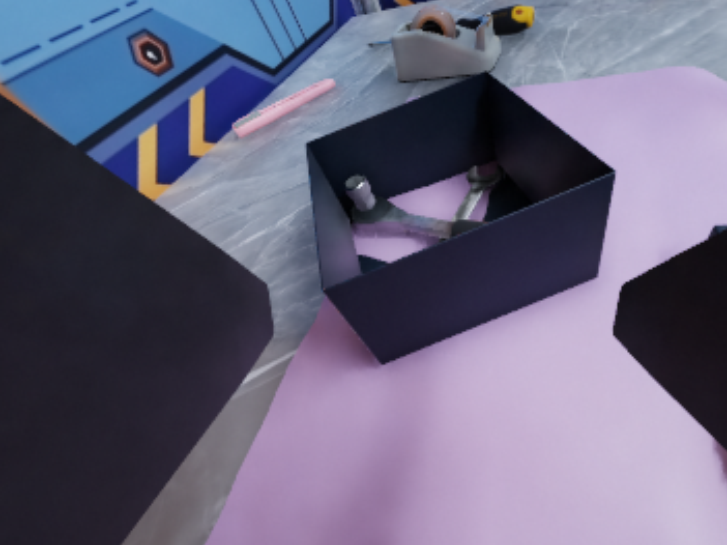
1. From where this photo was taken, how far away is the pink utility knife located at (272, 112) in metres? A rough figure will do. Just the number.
0.45
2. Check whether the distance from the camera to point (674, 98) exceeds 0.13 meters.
yes
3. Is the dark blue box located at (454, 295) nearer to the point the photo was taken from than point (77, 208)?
no
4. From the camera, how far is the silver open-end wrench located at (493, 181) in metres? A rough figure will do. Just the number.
0.23
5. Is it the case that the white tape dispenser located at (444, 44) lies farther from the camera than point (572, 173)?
yes
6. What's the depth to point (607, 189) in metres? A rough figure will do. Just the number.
0.13
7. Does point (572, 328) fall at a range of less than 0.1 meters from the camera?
no
